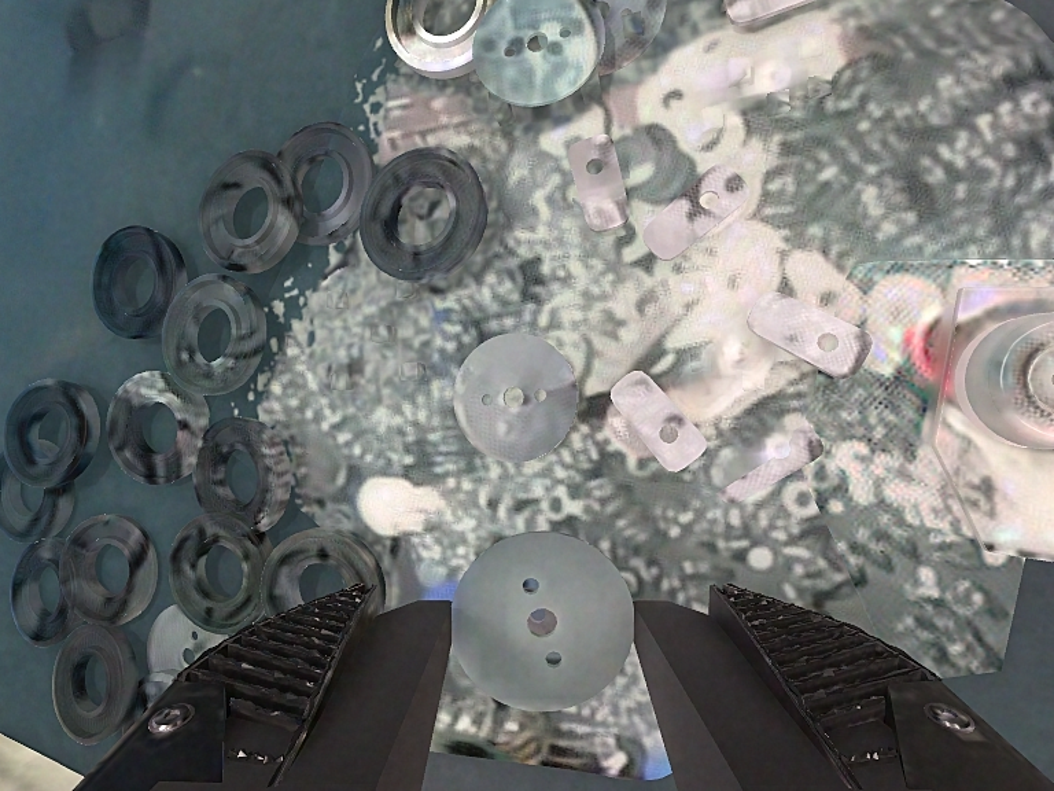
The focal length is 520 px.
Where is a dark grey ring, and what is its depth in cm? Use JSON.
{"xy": [449, 164], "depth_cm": 18.0}
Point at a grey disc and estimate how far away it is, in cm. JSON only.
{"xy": [594, 609], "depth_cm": 12.4}
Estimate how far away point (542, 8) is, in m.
0.172
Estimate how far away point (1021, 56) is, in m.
0.143
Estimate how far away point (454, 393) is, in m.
0.183
